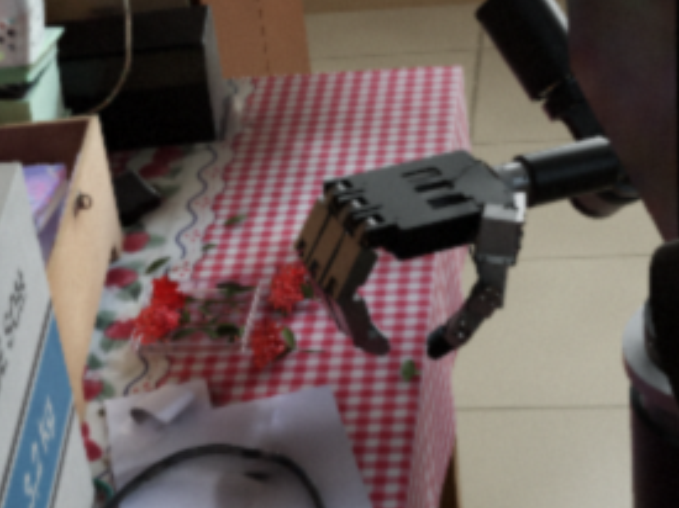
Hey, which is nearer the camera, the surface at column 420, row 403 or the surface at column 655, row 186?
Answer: the surface at column 655, row 186
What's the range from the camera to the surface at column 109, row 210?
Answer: 1.87 m
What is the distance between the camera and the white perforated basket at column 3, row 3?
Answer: 1.81 m
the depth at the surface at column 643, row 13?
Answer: 1.04 m
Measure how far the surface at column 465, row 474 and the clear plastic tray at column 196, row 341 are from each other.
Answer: 1.06 m
